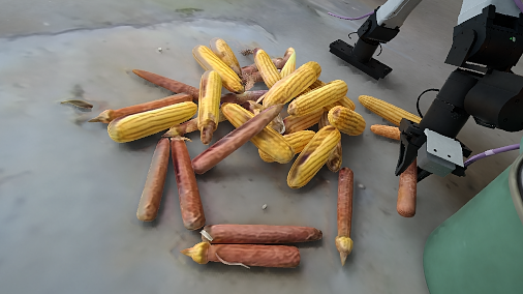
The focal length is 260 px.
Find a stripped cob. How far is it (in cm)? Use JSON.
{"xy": [217, 237], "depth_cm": 37.6}
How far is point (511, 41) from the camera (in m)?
0.367
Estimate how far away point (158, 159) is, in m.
0.437
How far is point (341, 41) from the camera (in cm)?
85.5
